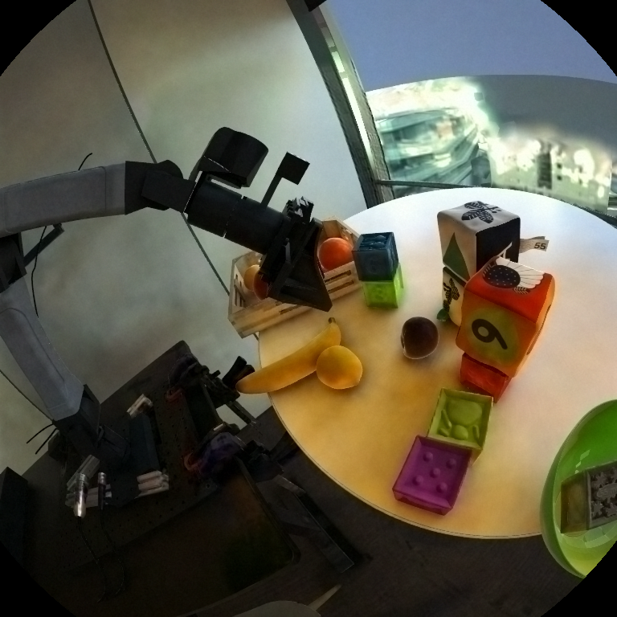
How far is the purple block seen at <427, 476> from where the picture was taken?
I'd say 17.4 cm.
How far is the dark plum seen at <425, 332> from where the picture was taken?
I'd say 29.7 cm.
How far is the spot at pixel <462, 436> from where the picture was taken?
I'd say 18.6 cm.
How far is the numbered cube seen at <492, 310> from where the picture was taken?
I'd say 18.6 cm.
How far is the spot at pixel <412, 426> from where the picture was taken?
I'd say 26.2 cm.
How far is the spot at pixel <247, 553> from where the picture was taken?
I'd say 21.6 cm.
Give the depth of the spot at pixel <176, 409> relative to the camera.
I'd say 43.3 cm.
